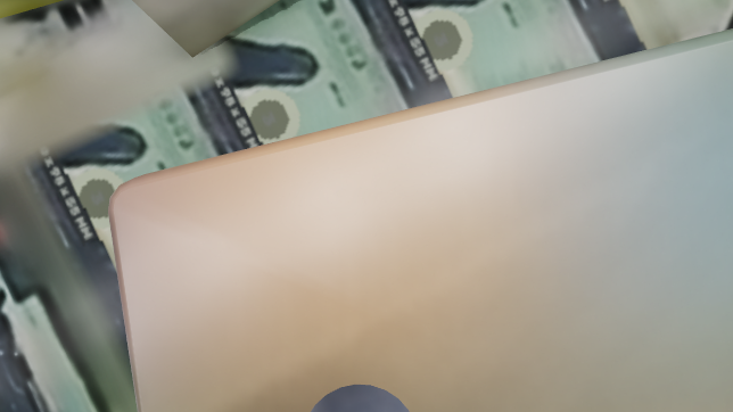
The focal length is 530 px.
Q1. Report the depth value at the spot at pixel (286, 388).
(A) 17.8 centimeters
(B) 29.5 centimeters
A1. (A) 17.8 centimeters

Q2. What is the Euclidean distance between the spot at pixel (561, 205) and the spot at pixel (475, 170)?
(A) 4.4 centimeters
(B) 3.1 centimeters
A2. (B) 3.1 centimeters

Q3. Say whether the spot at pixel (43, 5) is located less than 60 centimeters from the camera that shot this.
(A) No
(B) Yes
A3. (B) Yes

